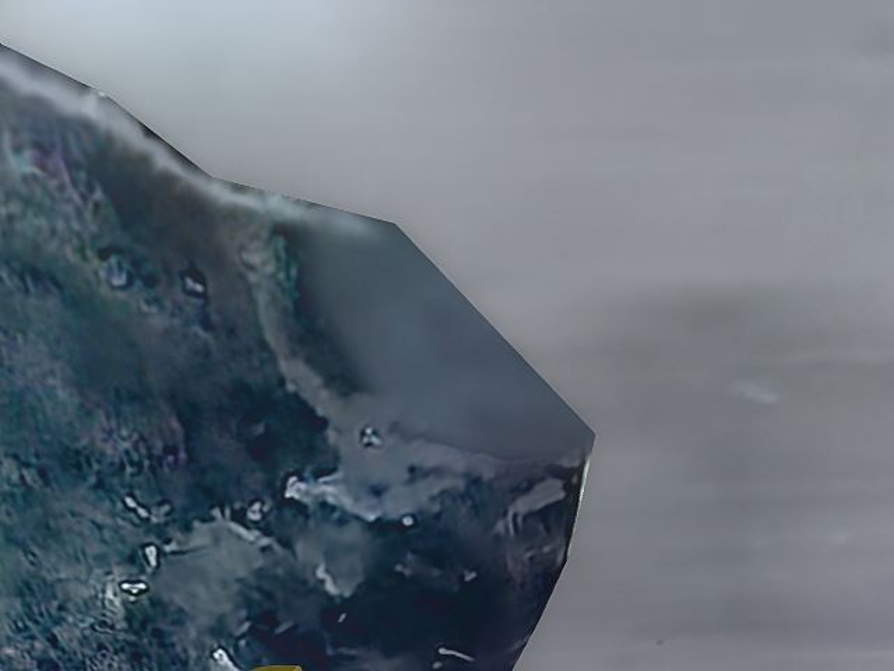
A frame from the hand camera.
Reaching point [55, 309] means the fingers travel 8.5 cm to the left, 4.6 cm up and 5.8 cm forward.
From the hand's current position, point [2, 544] is to the left.
Measured sideways from the fingers, the position of point [261, 612] is 4.6 cm to the left.
Measured from the camera, point [2, 544] is 14.7 cm away.
Only counting the approach direction, point [261, 612] is forward of the fingertip plane by 6.5 cm.
